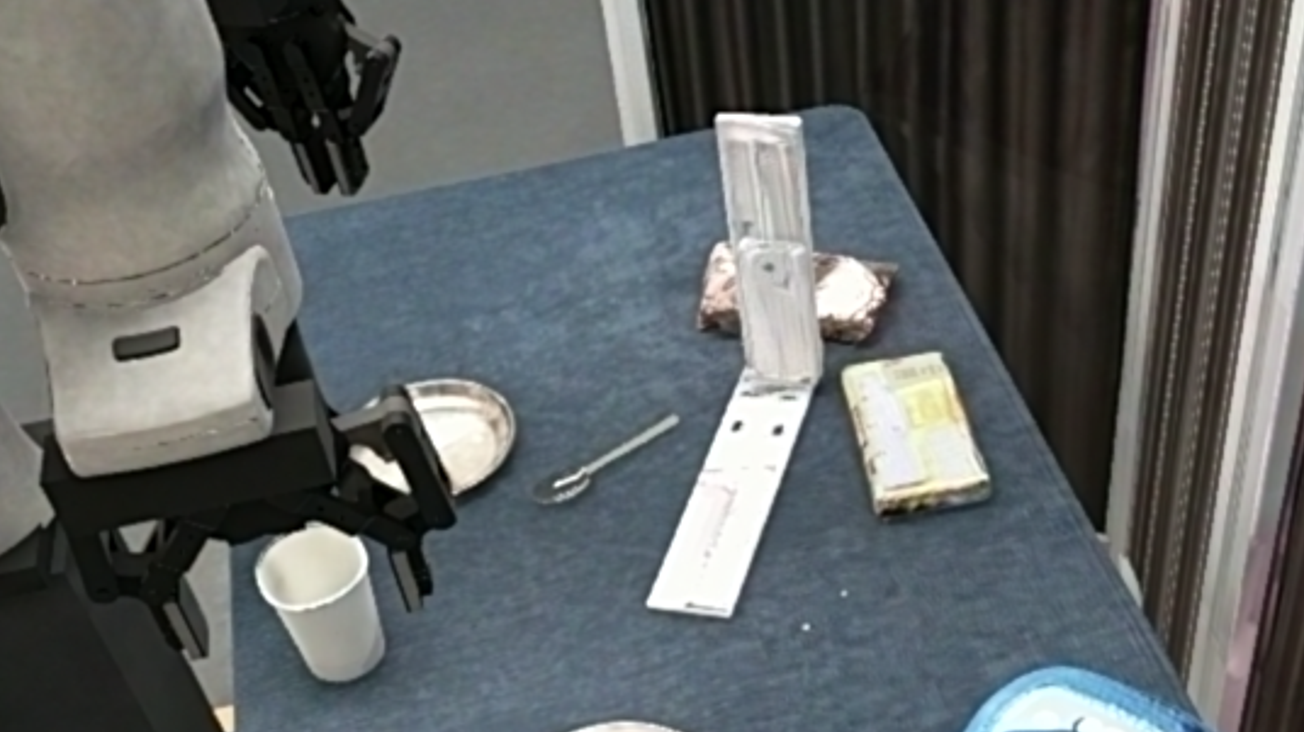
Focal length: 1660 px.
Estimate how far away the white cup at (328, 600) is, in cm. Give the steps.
True size ≈ 6.0 cm
Endpoints: (284, 623), (369, 581)
Size in pixels = √((369 − 284)² + (623 − 581)²) = 95 px
Distance = focal length × true size / size in pixels = 1660 × 6.0 / 95 = 104.8 cm
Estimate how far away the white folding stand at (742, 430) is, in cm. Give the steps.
True size ≈ 33.8 cm
Endpoints: (716, 617), (787, 117)
Size in pixels = √((787 − 716)² + (617 − 117)²) = 505 px
Distance = focal length × true size / size in pixels = 1660 × 33.8 / 505 = 111.1 cm
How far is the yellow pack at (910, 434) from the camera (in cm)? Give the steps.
True size ≈ 7.9 cm
Endpoints: (861, 447), (967, 419)
Size in pixels = √((967 − 861)² + (447 − 419)²) = 110 px
Distance = focal length × true size / size in pixels = 1660 × 7.9 / 110 = 119.2 cm
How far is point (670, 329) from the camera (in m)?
1.33
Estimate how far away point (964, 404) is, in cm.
123.0
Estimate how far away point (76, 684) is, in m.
1.29
